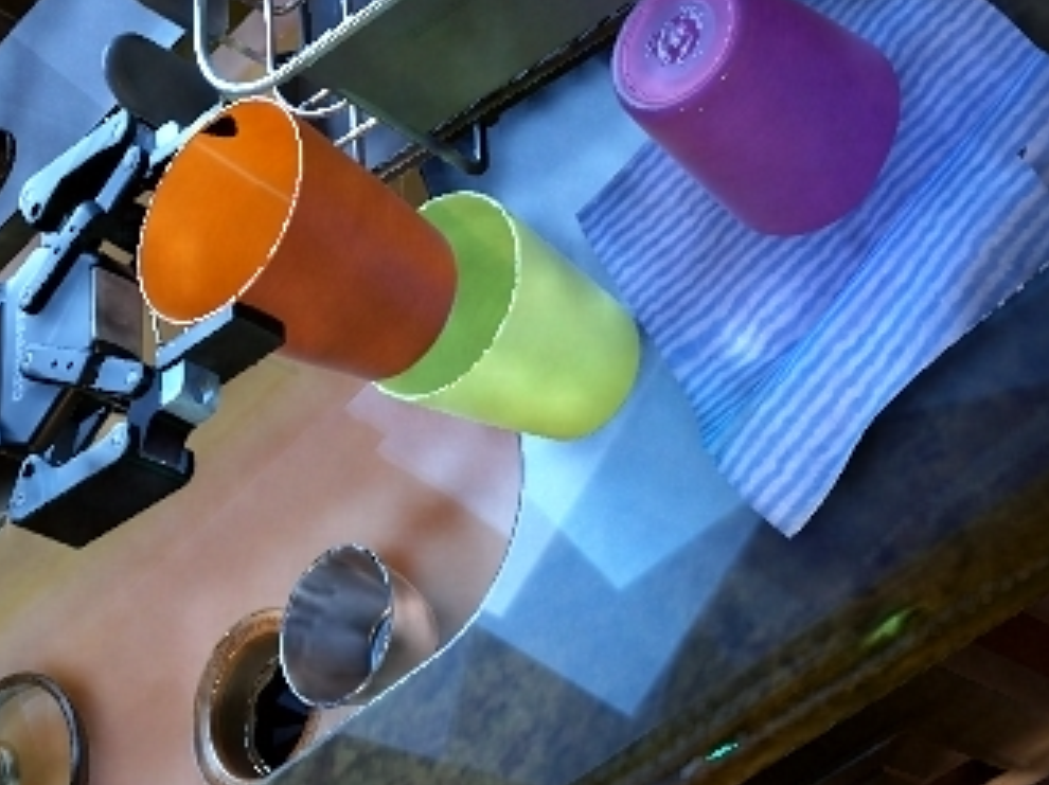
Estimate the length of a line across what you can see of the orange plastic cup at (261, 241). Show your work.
Physical size ≈ 10.3 cm
Edge pixels: (165, 169), (419, 359)
Size in pixels = √((419 - 165)² + (359 - 169)²) = 317 px
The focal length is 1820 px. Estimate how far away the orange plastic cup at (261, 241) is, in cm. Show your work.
Distance = focal length × physical size / size in pixels = 1820 × 10.3 / 317 = 59.1 cm
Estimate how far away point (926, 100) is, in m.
0.601
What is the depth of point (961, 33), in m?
0.601
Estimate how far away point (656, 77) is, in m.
0.590
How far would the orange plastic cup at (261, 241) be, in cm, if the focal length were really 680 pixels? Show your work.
Distance = focal length × physical size / size in pixels = 680 × 10.3 / 317 = 22.1 cm
